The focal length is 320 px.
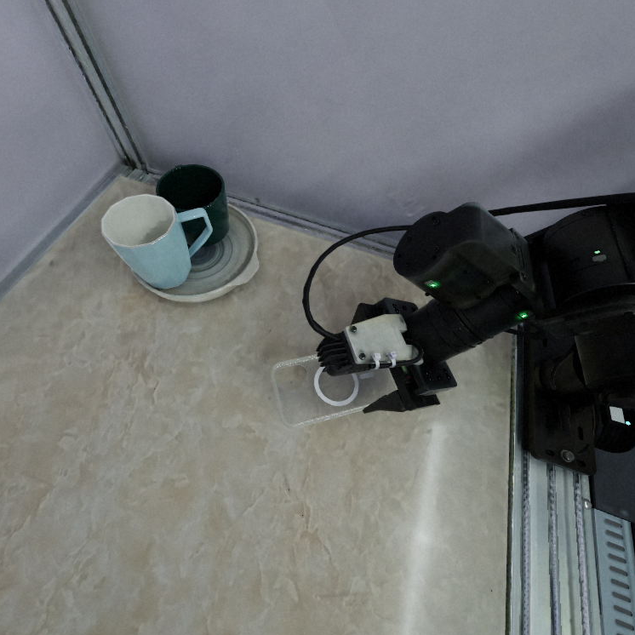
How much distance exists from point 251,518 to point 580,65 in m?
0.57

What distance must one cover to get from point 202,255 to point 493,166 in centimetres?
43.1

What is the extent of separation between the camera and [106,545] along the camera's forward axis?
12.99 inches

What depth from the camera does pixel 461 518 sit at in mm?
371

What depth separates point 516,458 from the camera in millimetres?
403

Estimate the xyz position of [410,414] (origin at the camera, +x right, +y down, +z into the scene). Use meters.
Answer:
(0.117, 0.121, 0.413)

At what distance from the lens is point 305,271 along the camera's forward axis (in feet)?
1.61

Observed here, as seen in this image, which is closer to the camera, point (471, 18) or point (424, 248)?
point (424, 248)

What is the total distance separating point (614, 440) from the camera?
1.454ft

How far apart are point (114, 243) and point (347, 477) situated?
372 millimetres

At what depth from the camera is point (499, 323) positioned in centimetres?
26.7

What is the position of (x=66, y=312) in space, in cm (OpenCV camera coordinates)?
(-34.7, -0.9, 42.7)

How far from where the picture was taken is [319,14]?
1.072ft

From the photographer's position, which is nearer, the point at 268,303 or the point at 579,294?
the point at 579,294

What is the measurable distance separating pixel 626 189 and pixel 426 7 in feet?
1.07

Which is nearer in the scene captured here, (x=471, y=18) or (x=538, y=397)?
(x=471, y=18)

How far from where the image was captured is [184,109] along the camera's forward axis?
1.585ft
